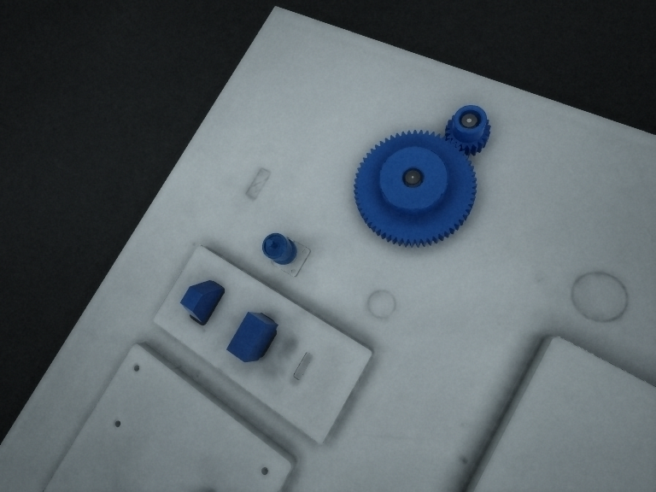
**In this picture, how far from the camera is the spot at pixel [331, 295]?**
210 mm

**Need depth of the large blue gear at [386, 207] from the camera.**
203 mm

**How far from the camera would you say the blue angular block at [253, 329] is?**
190 mm

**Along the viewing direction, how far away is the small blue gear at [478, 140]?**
199 mm

